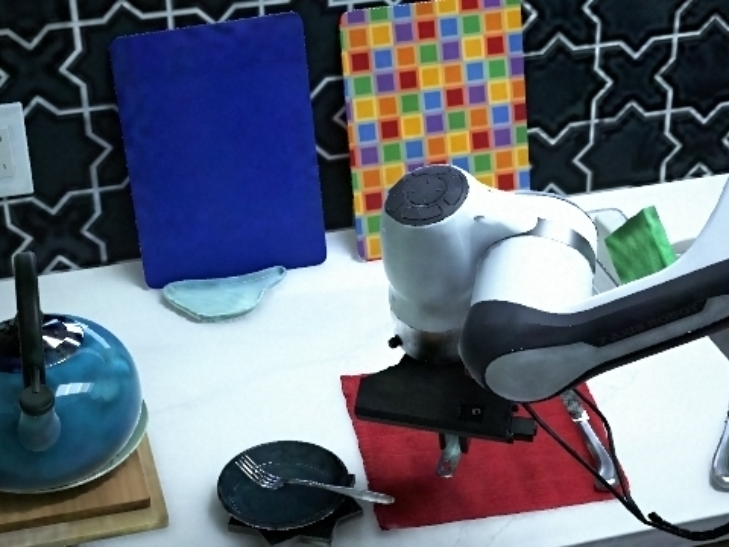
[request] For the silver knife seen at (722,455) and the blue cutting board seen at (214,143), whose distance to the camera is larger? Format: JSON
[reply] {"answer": "blue cutting board"}
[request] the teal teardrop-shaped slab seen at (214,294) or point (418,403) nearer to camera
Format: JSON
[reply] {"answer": "point (418,403)"}
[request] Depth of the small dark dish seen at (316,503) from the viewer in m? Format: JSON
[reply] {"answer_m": 1.51}
